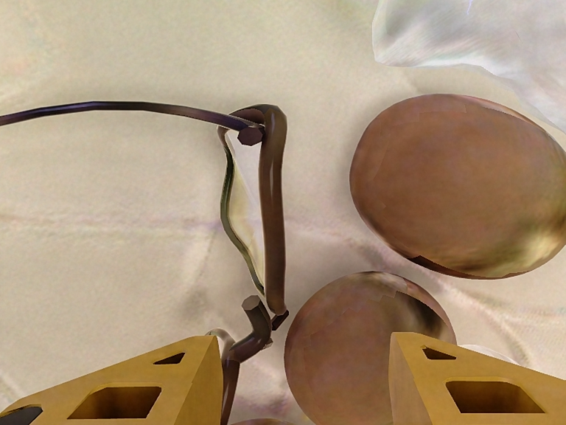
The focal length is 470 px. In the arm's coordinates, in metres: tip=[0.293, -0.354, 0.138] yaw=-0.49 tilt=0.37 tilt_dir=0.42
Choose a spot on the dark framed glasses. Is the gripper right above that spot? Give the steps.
Dark framed glasses: at (259, 175)
Where the gripper would land: (266, 269)
Gap right in the picture ~ -0.002 m
Gap up in the picture ~ 0.029 m
Picture right, in the arm's axes = (cos(yaw), sin(yaw)) = (cos(-0.49), sin(-0.49)) = (0.882, -0.471)
Picture up, in the arm's axes = (-sin(yaw), cos(yaw)) = (0.471, 0.882)
Move = gap right * picture right + gap up * picture up = -0.002 * (0.882, -0.471) + 0.029 * (0.471, 0.882) = (0.012, 0.027) m
Target = tip + move = (0.293, -0.354) + (0.012, 0.027) = (0.305, -0.327) m
Distance to move = sqrt(0.012**2 + 0.027**2) = 0.030 m
Lined up (within 0.02 m)? 0.030 >= 0.02, so no
